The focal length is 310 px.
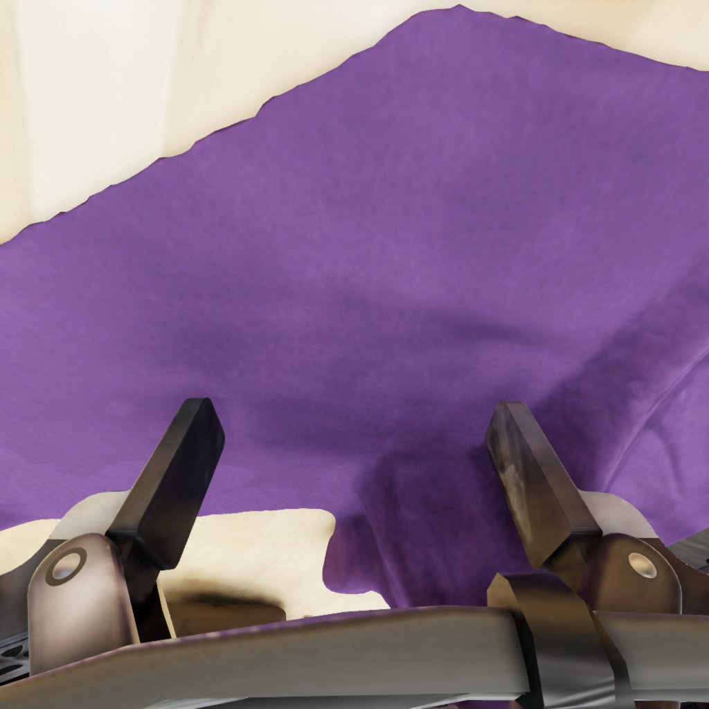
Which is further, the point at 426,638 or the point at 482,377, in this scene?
the point at 482,377

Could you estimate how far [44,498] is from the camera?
0.152 meters

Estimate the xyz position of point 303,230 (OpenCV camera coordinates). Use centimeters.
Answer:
(-1.3, -3.2, 7.8)

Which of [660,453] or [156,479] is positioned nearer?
[156,479]

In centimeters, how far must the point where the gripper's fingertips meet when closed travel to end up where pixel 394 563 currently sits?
7.2

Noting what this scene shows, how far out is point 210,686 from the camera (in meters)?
0.023

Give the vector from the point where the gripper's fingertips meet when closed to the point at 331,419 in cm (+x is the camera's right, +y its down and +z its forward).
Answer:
(-0.9, 1.3, 1.4)

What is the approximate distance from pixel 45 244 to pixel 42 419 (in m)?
0.077

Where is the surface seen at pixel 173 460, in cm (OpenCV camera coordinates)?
(-4.3, 2.5, 7.3)

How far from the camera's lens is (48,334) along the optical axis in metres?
0.095

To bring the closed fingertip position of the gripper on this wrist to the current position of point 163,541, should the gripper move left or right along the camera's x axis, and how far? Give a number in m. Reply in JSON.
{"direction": "left", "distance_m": 0.043}

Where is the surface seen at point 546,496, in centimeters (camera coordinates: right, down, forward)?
(4.3, 3.2, 6.9)

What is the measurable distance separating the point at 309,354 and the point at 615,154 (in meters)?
0.093

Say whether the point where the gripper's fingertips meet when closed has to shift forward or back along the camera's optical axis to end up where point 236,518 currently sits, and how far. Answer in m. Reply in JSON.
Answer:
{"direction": "forward", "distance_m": 0.069}

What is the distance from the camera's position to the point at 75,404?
0.373 ft

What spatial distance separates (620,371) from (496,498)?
0.065 meters

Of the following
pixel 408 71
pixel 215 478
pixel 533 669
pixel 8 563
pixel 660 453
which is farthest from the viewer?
pixel 8 563

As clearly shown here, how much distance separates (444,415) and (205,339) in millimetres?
91

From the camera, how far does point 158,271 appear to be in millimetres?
84

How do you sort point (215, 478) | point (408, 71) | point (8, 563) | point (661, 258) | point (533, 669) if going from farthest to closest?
point (8, 563) > point (215, 478) > point (661, 258) > point (408, 71) > point (533, 669)

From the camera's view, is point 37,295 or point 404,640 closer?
point 404,640

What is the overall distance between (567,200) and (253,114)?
76mm

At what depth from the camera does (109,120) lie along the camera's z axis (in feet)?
0.220

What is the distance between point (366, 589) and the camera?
0.516 feet

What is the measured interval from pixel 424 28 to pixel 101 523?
4.57 inches

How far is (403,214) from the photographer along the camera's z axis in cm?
7.7

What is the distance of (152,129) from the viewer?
2.68 inches
